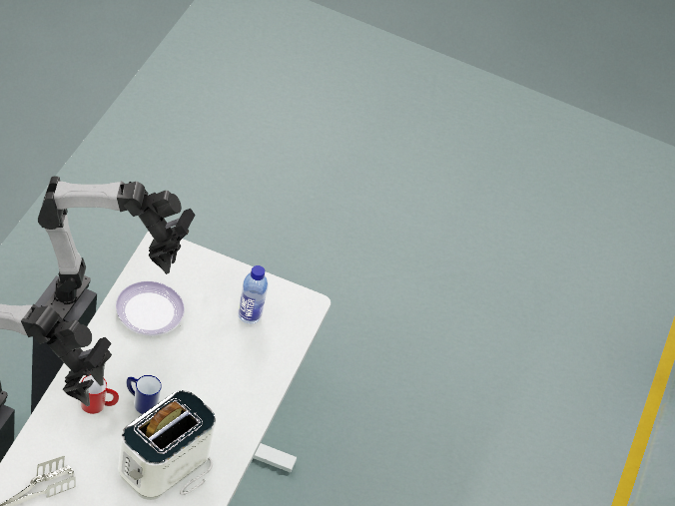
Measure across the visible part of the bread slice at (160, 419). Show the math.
Real size: about 10.9 cm
Edge pixels: (146, 429), (180, 405)
Apparent size = sqrt((180 - 146)^2 + (429 - 405)^2) = 42 px
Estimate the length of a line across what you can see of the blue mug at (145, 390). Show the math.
Real size: about 8.4 cm
Edge pixels: (133, 395), (161, 385)
Apparent size = sqrt((161 - 133)^2 + (395 - 385)^2) = 30 px
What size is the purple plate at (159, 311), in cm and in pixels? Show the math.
Real size: about 19.9 cm
Edge pixels: (116, 308), (184, 308)
Apparent size = 184 - 116 = 68 px
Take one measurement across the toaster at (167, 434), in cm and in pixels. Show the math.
Real size: about 26.9 cm
Edge pixels: (163, 494), (170, 394)
Apparent size = sqrt((170 - 163)^2 + (494 - 394)^2) = 100 px
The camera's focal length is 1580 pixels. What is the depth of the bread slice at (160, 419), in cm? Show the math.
Depth = focal length * real size / apparent size = 1580 * 10.9 / 42 = 410.0 cm
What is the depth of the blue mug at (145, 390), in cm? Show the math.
Depth = focal length * real size / apparent size = 1580 * 8.4 / 30 = 442.4 cm
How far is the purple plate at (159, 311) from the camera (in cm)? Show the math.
Depth = focal length * real size / apparent size = 1580 * 19.9 / 68 = 462.4 cm
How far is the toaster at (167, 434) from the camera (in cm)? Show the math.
Depth = focal length * real size / apparent size = 1580 * 26.9 / 100 = 425.0 cm
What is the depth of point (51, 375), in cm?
492.9
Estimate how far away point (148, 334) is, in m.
4.54
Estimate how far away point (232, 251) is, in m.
5.88
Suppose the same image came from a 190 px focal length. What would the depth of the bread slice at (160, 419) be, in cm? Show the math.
Depth = focal length * real size / apparent size = 190 * 10.9 / 42 = 49.3 cm
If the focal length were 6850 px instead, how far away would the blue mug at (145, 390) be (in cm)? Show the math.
Depth = focal length * real size / apparent size = 6850 * 8.4 / 30 = 1918.0 cm
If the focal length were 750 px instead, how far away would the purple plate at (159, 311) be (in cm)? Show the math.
Depth = focal length * real size / apparent size = 750 * 19.9 / 68 = 219.5 cm
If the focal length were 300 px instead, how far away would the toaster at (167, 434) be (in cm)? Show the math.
Depth = focal length * real size / apparent size = 300 * 26.9 / 100 = 80.7 cm
